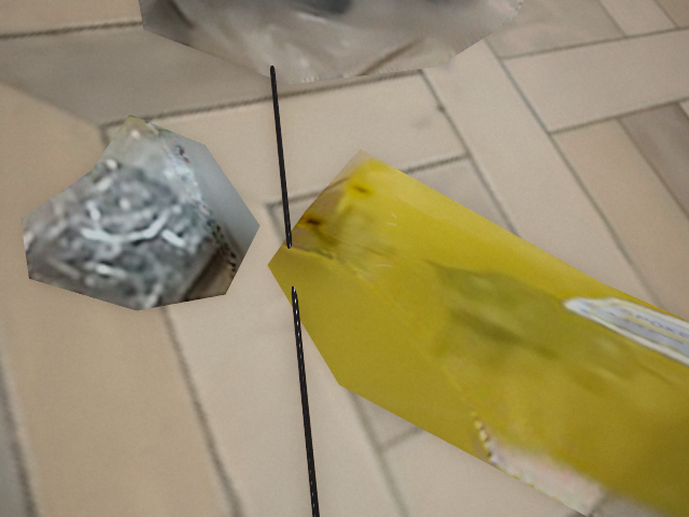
**In three-dimensional space, how far apart are the yellow bag @ (x=542, y=395) and the black spoke @ (x=303, y=373), in cm? Roughly is fine. Use a full sentence.**
The black spoke @ (x=303, y=373) lies at a distance from the yellow bag @ (x=542, y=395) of about 10 centimetres.

**Give me the difference in range between the spot at pixel (x=273, y=108) and the yellow bag @ (x=542, y=395), the first being farther. Measure in cm. Roughly is fine. Use a full sentence.**
The depth gap between the yellow bag @ (x=542, y=395) and the farther spot at pixel (x=273, y=108) is 4 centimetres.

**What distance is the spot at pixel (x=406, y=401) from the camera at, in cm? Roughly is fine. Use a full sentence.**
From the lens, the spot at pixel (x=406, y=401) is about 21 centimetres away.

**What's the distance from my viewpoint to the black spoke @ (x=303, y=373), in cm? Roughly is fine. Use a full sentence.**
From the lens, the black spoke @ (x=303, y=373) is about 21 centimetres away.

**which one is more distant the spot at pixel (x=517, y=460) or the spot at pixel (x=364, y=43)
Use a full sentence.**
Of the spot at pixel (x=517, y=460) and the spot at pixel (x=364, y=43), the camera is farther from the spot at pixel (x=364, y=43).

**From the camera, how far is the spot at pixel (x=478, y=453), in cm? Roughly is fine. Use a full sentence.**
The spot at pixel (x=478, y=453) lies at roughly 21 centimetres from the camera.

